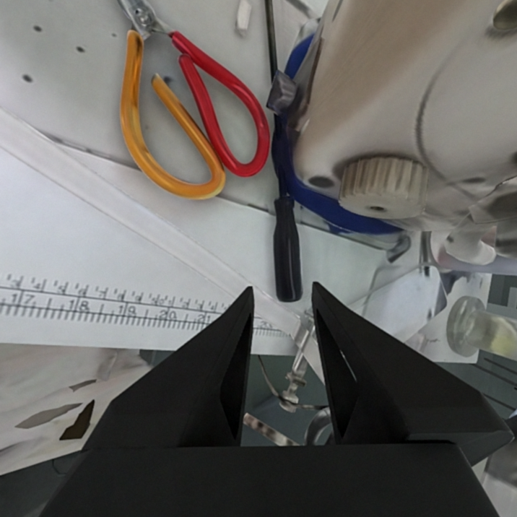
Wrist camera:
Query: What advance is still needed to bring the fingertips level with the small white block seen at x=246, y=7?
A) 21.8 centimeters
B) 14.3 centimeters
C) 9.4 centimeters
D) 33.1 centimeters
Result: B)
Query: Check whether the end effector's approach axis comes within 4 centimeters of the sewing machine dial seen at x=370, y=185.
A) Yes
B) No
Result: B)
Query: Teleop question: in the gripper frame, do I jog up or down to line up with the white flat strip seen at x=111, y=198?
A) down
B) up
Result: B)
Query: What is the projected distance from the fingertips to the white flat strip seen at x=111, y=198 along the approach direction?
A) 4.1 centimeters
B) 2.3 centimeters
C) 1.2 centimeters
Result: A)
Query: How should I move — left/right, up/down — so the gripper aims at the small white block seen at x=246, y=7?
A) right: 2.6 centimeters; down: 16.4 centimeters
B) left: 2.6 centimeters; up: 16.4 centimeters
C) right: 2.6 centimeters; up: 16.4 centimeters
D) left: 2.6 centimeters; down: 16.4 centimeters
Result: B)
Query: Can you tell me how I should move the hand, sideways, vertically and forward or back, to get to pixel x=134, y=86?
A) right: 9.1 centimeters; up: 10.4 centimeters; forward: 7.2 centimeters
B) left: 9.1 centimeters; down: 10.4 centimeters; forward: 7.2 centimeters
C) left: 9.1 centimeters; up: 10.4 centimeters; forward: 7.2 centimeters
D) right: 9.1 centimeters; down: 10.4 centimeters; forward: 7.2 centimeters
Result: C)
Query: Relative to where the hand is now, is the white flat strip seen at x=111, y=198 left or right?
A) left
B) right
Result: A)
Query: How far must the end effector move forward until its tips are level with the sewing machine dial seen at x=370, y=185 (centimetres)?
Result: 1.0 centimeters
